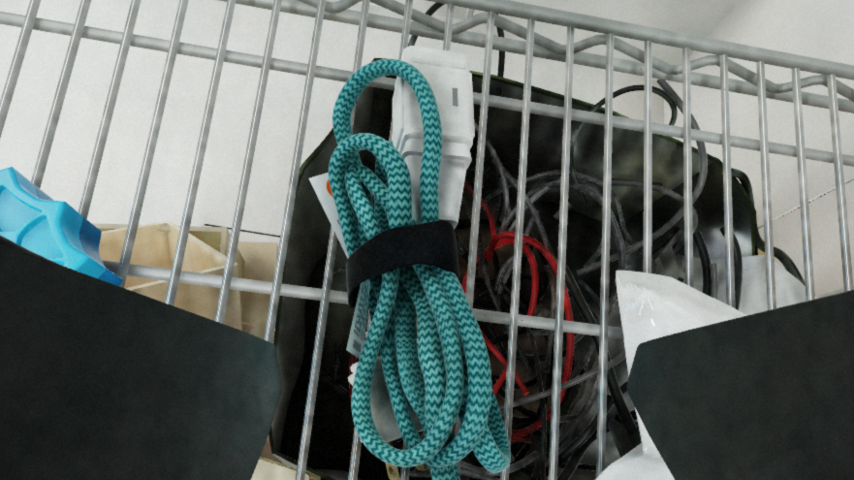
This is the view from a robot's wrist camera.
Query: How far are the tips of the gripper jaws from the teal cable? Roughly is fine.
Result: I estimate 3 inches.
Query: gripper has to go right for the spot at 292,191?
Result: No.
